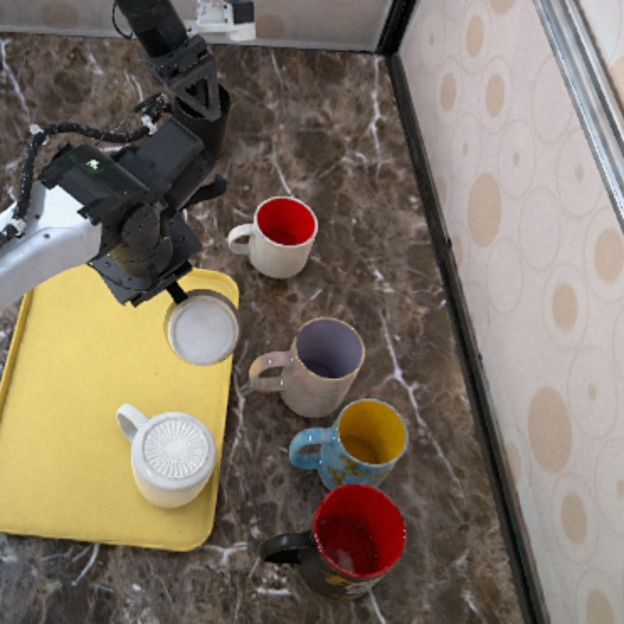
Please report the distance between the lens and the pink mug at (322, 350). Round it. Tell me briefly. 113 cm.
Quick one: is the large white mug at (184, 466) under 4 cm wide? no
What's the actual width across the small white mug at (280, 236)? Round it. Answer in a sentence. It's about 9 cm across.
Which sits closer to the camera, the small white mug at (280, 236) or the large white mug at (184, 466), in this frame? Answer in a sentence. The large white mug is the nearer one.
